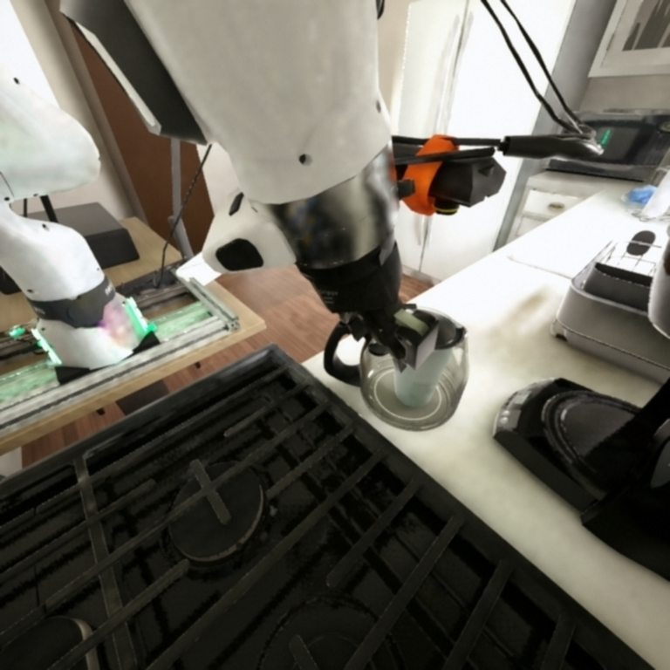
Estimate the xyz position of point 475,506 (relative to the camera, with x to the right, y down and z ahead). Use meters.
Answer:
(0.164, 0.201, 0.346)

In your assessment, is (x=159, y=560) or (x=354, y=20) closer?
(x=354, y=20)

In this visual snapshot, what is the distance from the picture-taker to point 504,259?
0.874 meters

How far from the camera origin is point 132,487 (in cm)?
37.8

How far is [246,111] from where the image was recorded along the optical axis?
11.1 cm

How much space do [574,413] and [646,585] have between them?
0.173 m

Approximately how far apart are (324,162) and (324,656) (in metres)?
0.373

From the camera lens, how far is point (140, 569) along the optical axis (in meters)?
0.325

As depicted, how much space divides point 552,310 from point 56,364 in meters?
1.017

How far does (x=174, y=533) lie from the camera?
329mm

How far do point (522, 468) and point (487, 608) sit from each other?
182 mm

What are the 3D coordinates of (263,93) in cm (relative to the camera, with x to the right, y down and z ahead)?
(-2.5, -8.6, 10.5)

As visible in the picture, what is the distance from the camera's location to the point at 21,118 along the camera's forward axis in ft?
1.206

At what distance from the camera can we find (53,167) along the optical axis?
410 mm

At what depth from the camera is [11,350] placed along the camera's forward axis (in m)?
0.612

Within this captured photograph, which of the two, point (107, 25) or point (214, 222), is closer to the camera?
point (107, 25)

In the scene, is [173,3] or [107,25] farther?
[107,25]
